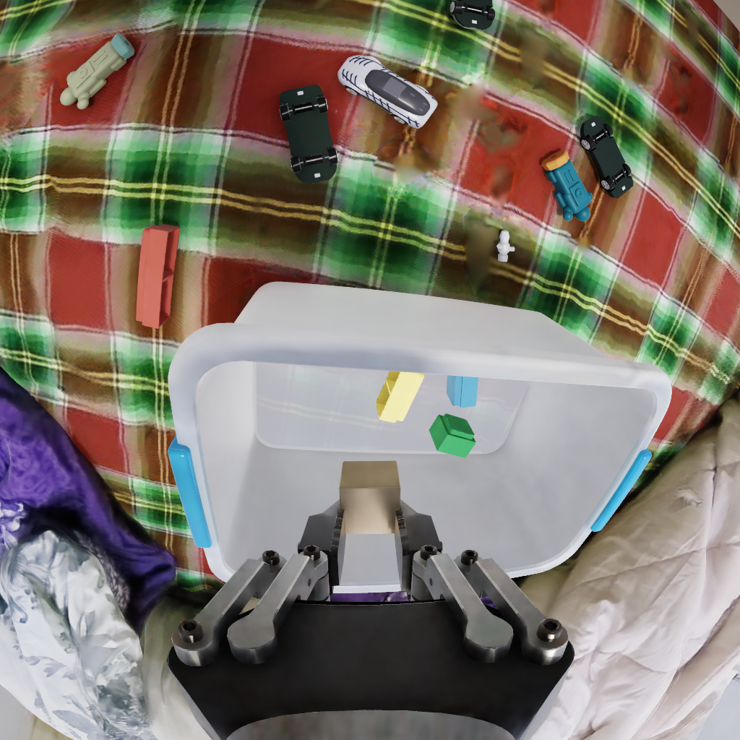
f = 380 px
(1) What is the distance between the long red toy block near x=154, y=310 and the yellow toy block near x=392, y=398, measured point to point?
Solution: 178mm
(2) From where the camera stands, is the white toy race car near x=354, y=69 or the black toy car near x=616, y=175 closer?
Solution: the white toy race car
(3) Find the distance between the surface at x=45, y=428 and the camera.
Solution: 260mm
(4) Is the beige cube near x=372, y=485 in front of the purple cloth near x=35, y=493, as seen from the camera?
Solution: yes
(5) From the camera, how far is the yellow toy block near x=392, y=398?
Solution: 271mm
